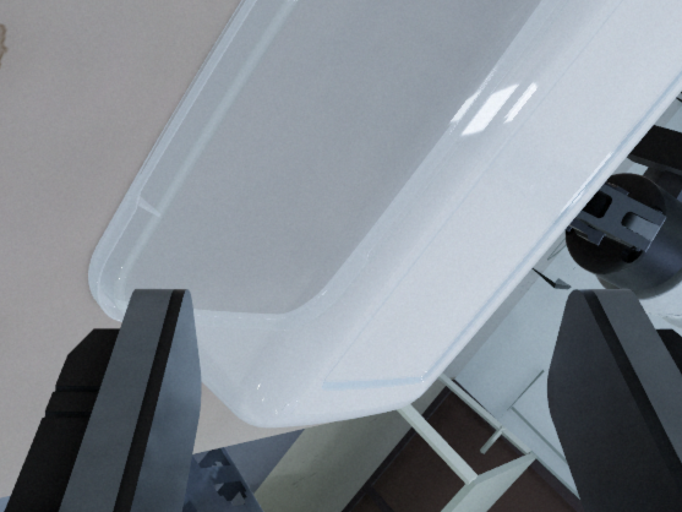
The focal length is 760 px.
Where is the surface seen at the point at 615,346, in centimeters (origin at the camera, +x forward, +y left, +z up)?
(8.9, -3.2, -1.1)

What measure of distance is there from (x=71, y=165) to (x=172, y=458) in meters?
0.221

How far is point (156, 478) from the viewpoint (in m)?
0.079

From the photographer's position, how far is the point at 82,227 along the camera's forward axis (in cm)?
30.9

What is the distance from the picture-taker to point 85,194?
0.980ft

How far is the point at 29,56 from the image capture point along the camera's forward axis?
0.244 meters

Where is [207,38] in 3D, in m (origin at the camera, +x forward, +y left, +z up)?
(0.291, 0.051, 0.083)

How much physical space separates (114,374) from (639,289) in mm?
529

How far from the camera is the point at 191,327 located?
0.331 ft

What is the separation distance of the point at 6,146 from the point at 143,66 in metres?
0.057

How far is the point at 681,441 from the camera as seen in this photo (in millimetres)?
77

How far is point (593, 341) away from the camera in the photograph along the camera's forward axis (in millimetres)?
94

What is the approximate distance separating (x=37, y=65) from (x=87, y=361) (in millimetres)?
188

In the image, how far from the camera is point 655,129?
56.3 cm

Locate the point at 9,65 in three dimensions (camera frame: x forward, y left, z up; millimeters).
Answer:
(241, 106, 61)

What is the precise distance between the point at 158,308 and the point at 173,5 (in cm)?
20.5

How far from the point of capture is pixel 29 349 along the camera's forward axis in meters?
0.335

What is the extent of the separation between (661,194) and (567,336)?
46.1 centimetres
